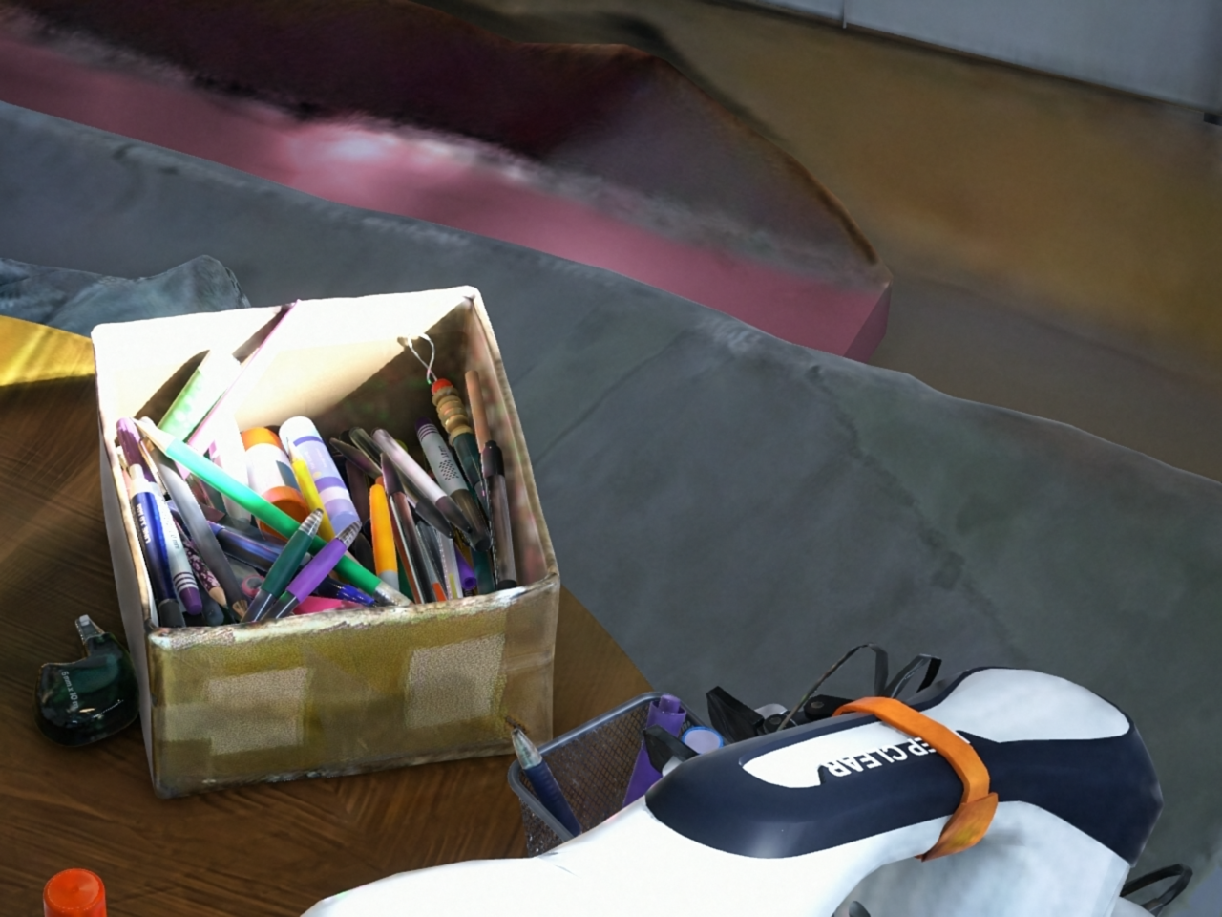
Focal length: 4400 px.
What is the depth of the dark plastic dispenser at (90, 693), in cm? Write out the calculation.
Actual span ≈ 5.3 cm
Edges: (48, 662), (130, 723)
Apparent span = sqrt((130 - 48)^2 + (723 - 662)^2) = 102 px
Depth = focal length * actual span / apparent span = 4400 * 5.3 / 102 = 228.6 cm
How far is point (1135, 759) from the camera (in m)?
1.63
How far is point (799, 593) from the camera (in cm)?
291.8
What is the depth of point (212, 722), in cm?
210.3
